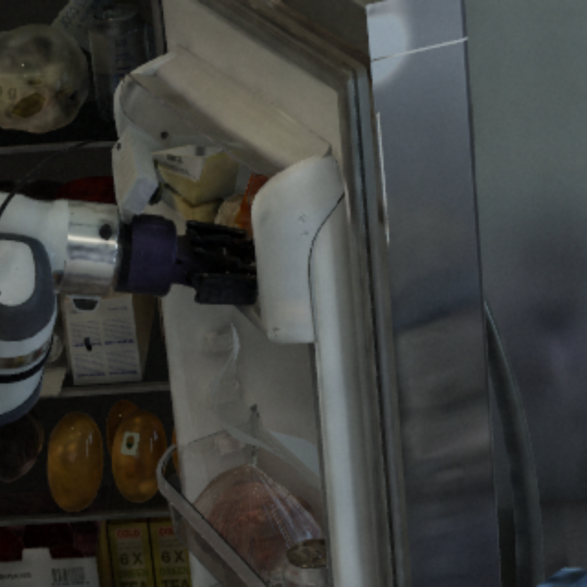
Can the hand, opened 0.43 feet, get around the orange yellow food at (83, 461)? Yep.
